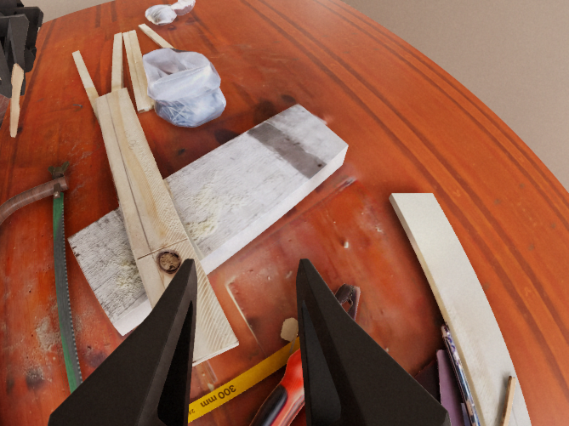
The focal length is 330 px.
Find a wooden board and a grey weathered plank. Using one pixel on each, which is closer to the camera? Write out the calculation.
Wooden board: pixel (130, 157), depth ≈ 33.0 cm
Grey weathered plank: pixel (246, 204), depth ≈ 29.1 cm
Comparison: 29.1 < 33.0
Answer: grey weathered plank
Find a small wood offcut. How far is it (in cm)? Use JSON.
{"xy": [16, 85], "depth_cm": 21.5}
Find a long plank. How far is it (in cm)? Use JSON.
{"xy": [477, 355], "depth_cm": 20.3}
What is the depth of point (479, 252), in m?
0.283
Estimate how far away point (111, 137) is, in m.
0.362
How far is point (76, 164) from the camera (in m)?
0.371
